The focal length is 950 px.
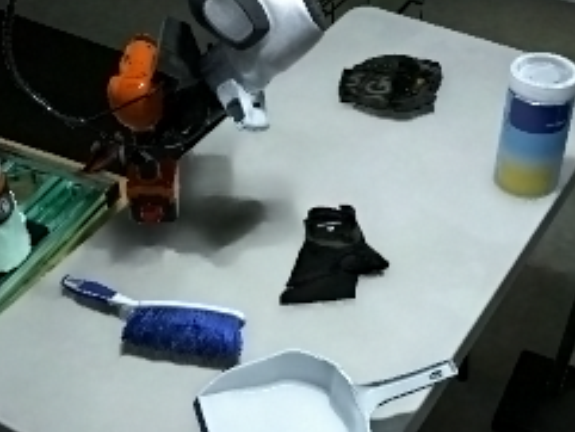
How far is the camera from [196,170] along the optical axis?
5.414 feet

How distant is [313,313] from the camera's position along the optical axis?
1.384 meters

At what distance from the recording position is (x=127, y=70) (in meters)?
1.374

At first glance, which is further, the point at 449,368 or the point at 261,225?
the point at 261,225

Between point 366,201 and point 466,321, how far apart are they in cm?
30.4

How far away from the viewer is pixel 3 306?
1583 mm

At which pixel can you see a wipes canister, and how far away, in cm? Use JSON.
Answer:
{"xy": [526, 161], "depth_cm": 152.1}

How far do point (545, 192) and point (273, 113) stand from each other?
0.519 m

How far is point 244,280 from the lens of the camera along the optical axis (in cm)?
144.2

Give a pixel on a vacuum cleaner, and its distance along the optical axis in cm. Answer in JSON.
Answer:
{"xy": [552, 406], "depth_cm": 224.2}

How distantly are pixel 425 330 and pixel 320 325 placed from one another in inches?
5.98

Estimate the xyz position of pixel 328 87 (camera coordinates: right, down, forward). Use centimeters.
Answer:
(8.0, -24.1, 183.6)

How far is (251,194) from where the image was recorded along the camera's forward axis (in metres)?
1.598

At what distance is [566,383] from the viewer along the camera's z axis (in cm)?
229.5

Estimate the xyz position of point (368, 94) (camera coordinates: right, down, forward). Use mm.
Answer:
(150, -219, 1761)

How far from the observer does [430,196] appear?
1580 millimetres

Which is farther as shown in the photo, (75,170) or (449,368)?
(75,170)

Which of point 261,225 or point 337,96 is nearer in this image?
point 261,225

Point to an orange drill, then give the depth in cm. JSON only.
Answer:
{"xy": [144, 187], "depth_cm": 145.5}

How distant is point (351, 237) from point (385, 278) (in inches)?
3.24
